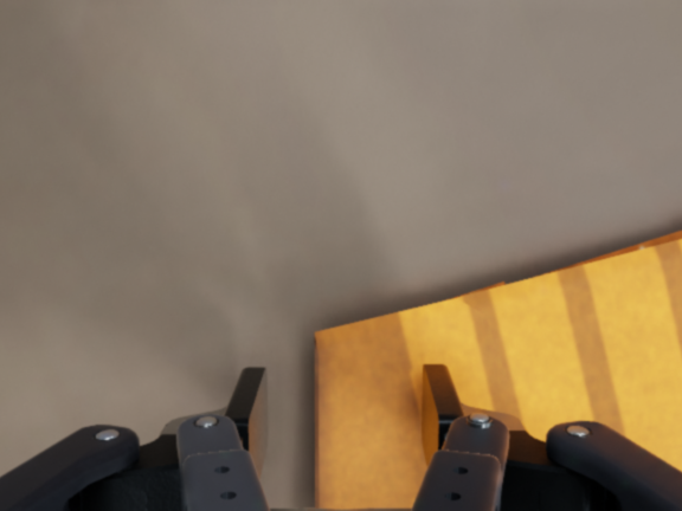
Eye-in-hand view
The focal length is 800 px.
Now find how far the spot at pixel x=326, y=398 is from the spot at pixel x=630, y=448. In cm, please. Looks like 8.8 cm.
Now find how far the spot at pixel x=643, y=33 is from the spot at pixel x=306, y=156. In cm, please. Looks like 9.3 cm.
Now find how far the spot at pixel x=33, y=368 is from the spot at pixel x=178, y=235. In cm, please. Looks like 5.5 cm.
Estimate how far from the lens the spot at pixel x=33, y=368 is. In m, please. 0.220 m, roughly.
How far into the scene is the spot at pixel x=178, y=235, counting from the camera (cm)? The depth is 21.4 cm.
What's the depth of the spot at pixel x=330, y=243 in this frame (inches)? Looks like 8.5 in.
